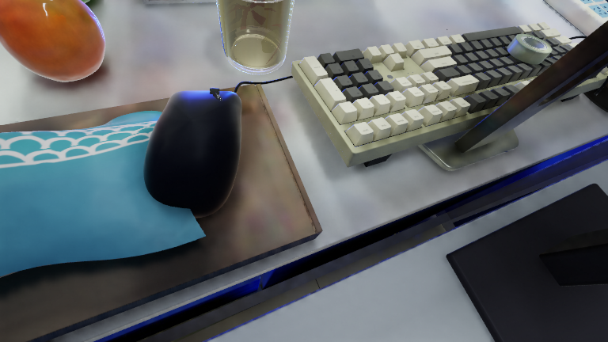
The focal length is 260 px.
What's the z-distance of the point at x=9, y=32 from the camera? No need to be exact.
20 cm
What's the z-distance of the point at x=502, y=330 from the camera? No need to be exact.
22 cm
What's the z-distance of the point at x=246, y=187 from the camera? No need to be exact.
21 cm
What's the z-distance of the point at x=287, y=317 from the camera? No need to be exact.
20 cm
